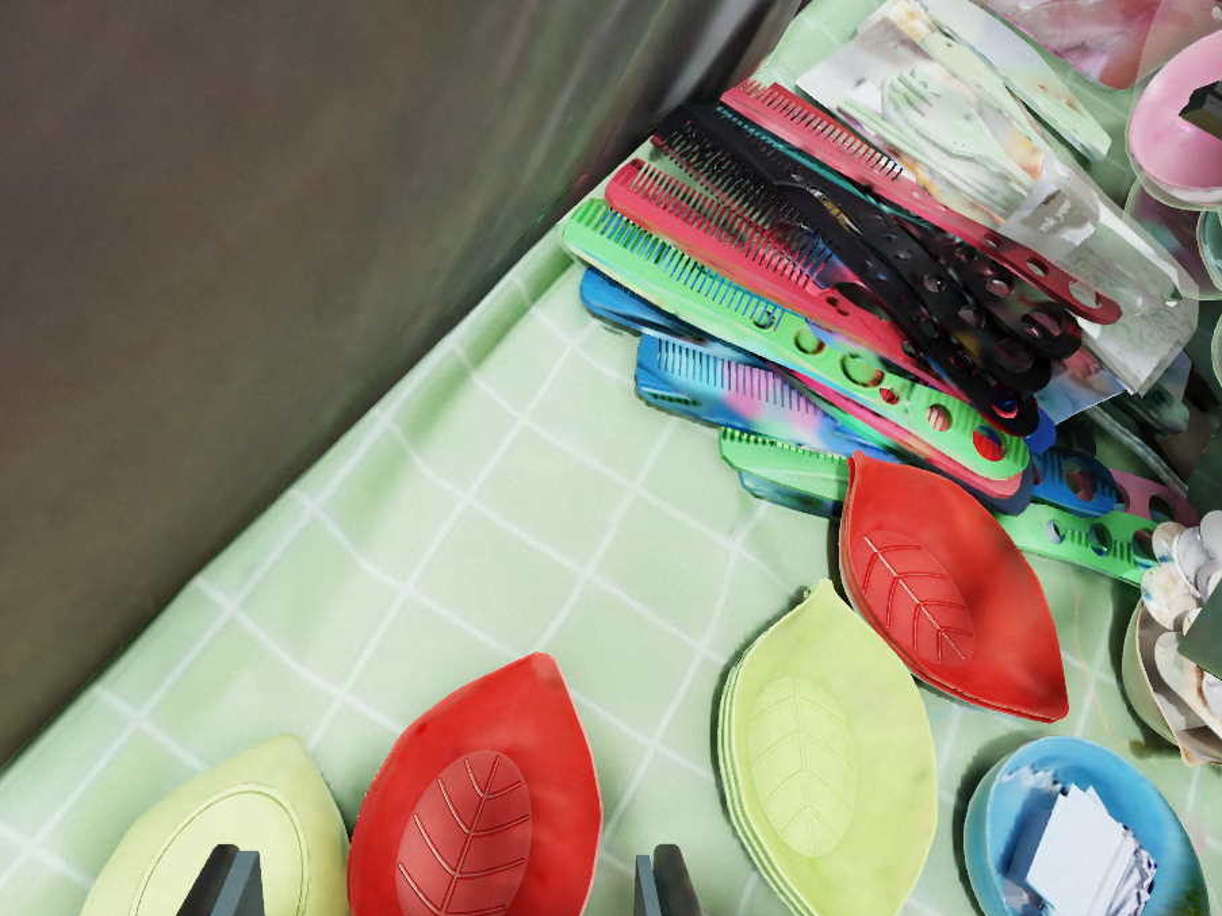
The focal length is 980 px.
Side to side, the width of the light green leaf bowl located at <793, 752> is about 0.08 m.
Between the light green leaf bowl located at <793, 752> and the red comb located at <878, 340>, the greater distance from the camera belongs to the red comb.
As for the clear plastic packet located at <961, 134> and the red leaf bowl located at <448, 892>, the farther away is the clear plastic packet.
Measured point to point, the red leaf bowl located at <448, 892> and the red comb located at <878, 340> are 0.27 m apart.
